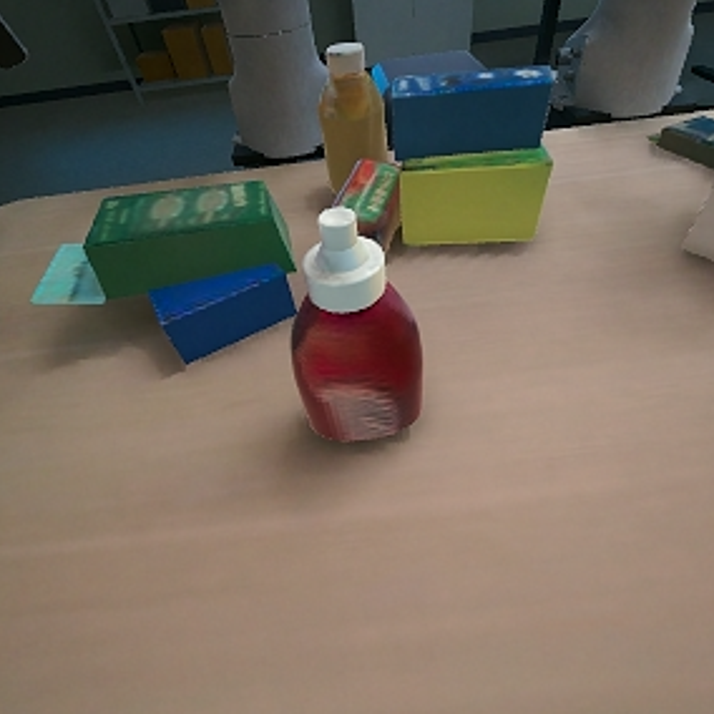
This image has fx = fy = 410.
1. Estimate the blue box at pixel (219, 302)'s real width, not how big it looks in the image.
about 5.7 cm
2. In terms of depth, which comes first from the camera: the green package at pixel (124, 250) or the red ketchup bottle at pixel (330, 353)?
the red ketchup bottle
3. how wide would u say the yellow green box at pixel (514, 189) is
about 8.4 cm
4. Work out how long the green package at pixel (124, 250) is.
about 21.1 cm
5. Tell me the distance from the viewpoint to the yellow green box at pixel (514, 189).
about 38.3 cm
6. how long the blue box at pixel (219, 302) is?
about 10.4 cm
